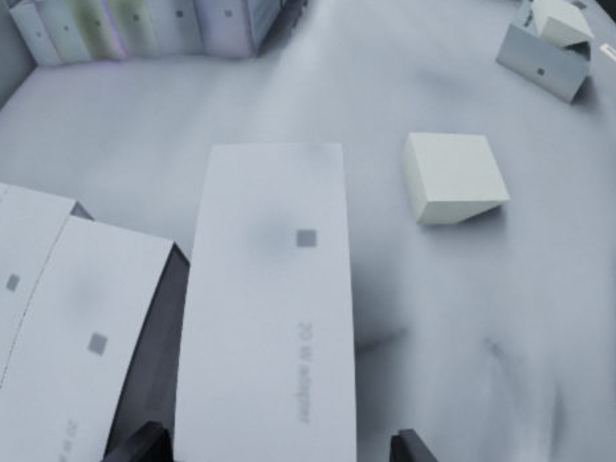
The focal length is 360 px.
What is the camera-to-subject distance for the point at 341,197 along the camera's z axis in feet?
0.345

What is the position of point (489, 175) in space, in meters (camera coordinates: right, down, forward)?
(0.102, -0.031, 0.181)

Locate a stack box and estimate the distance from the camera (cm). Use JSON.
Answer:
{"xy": [219, 1], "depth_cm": 22.5}

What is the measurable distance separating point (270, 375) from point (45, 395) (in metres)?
0.067

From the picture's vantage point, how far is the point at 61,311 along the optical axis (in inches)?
3.42

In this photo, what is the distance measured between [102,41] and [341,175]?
0.303 meters

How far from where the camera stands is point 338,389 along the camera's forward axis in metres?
0.079

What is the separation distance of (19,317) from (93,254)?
3.5cm

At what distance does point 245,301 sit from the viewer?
0.090m

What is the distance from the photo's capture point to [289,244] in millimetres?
98

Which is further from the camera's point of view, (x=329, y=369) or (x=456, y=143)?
(x=456, y=143)

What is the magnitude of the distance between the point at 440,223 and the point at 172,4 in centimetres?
25.7

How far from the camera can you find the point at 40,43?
0.263 metres

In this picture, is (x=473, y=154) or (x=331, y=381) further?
(x=473, y=154)

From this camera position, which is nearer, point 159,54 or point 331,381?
point 331,381

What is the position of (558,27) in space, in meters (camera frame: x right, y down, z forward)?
(0.213, -0.173, 0.215)

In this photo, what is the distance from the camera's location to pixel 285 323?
8.7 cm

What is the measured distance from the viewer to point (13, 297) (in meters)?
0.088
